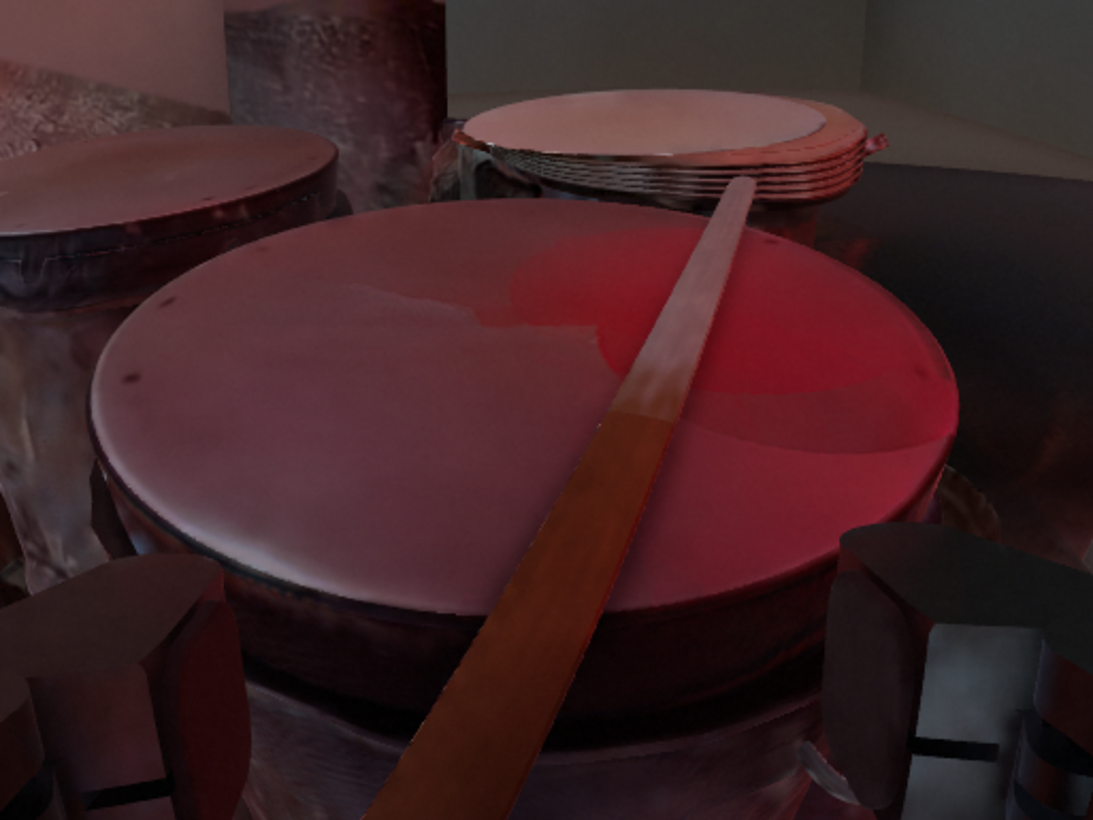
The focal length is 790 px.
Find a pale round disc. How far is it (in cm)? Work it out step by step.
Pixel: (582, 128)
Opposite edges: (467, 122), (826, 122)
Size in pixels = 826 - 467 = 359 px
Physical size ≈ 38.2 cm
Distance from the camera = focal length · physical size / size in pixels = 790 · 38.2 / 359 = 84.1 cm
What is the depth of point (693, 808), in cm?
23.4
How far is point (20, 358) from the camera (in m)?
0.511
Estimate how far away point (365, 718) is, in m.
0.209
